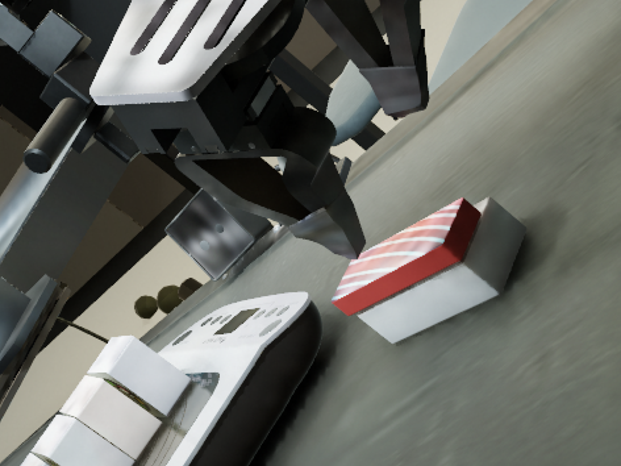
**Question:** What's the extra depth of point (x=315, y=261) beyond point (x=395, y=441)?
**Answer:** about 23.2 centimetres

**Question:** What's the extra depth of point (x=280, y=273) beyond the white sushi slice near (x=119, y=431)?
**Answer:** about 15.0 centimetres

**Question:** What's the extra depth of point (x=205, y=340) beyond point (x=467, y=369)?
**Answer:** about 18.7 centimetres

